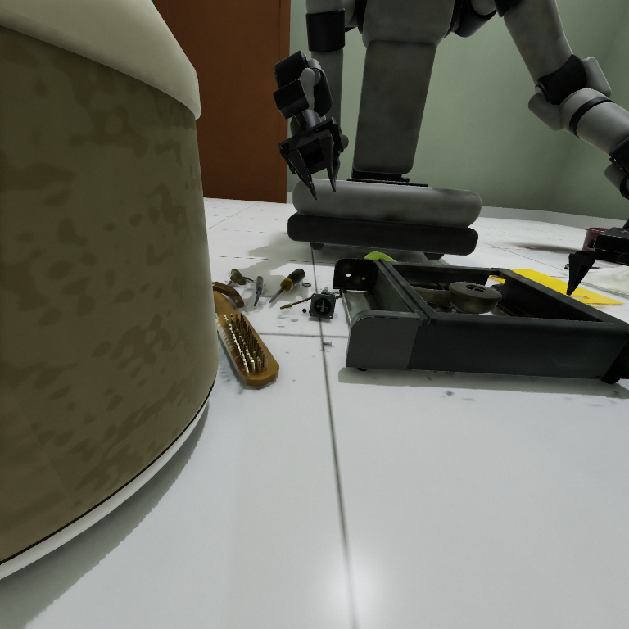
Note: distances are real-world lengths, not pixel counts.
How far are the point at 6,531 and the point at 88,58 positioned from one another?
0.19 meters

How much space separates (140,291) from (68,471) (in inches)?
3.45

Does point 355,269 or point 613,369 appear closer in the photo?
point 613,369

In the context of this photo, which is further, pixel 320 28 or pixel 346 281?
pixel 320 28

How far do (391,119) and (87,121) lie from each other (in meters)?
0.82

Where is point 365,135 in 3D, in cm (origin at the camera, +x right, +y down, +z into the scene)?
(13.9, -48.7, 73.6)

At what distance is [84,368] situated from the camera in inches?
4.57

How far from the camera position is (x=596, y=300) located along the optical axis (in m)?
0.60

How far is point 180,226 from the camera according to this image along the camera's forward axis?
0.15m

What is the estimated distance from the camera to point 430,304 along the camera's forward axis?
45.3 cm

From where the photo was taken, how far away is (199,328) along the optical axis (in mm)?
185

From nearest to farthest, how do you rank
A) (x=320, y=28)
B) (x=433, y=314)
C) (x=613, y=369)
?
(x=433, y=314), (x=613, y=369), (x=320, y=28)

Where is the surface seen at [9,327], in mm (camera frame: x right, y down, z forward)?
(-105, 4, 93)

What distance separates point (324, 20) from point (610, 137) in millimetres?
604

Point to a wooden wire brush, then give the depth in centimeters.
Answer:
[263, 373], 28.6 centimeters

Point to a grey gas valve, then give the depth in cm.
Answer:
(327,300), 43.1 cm

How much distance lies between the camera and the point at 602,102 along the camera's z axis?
0.52 metres

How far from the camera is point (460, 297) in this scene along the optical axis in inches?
15.56

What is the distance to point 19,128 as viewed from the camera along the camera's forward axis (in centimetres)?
8.2
